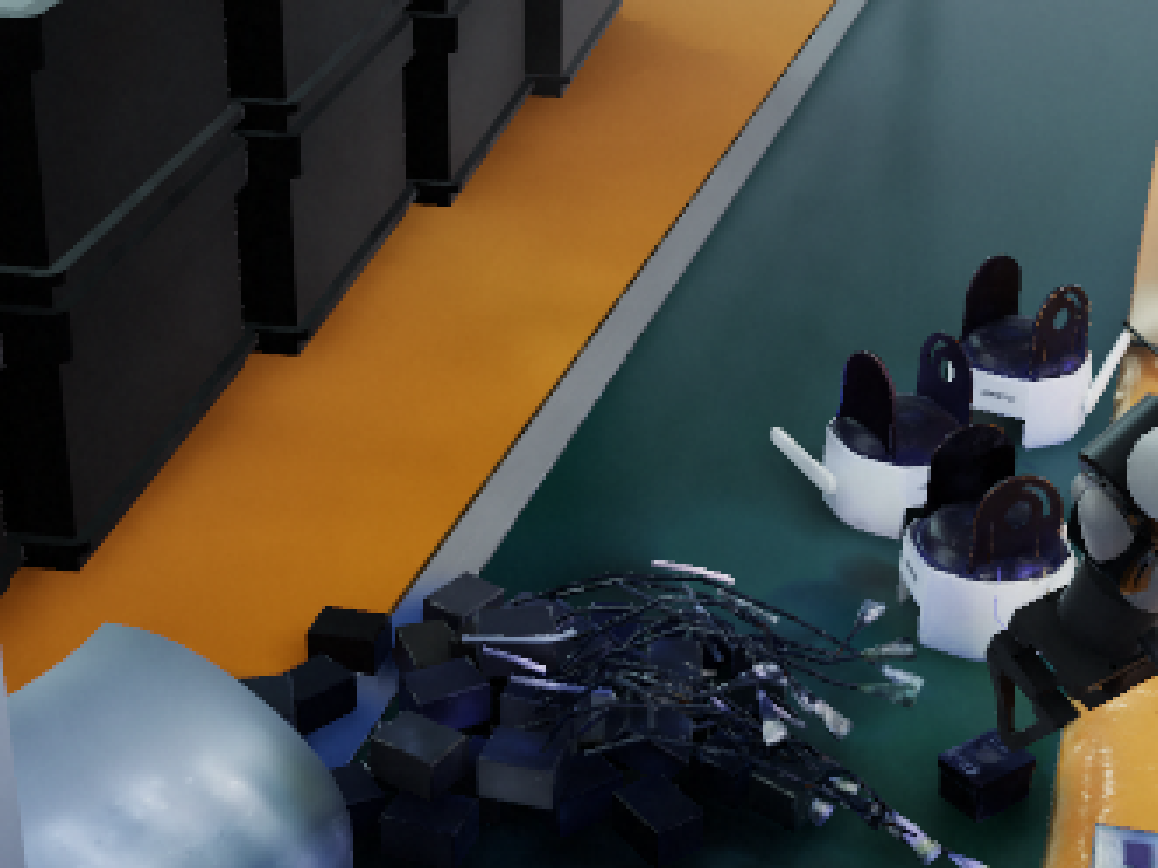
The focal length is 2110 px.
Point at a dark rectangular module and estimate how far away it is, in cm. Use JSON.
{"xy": [505, 754], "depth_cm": 131.3}
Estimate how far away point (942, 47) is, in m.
2.945
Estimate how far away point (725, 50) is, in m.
2.884
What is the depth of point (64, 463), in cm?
156.5
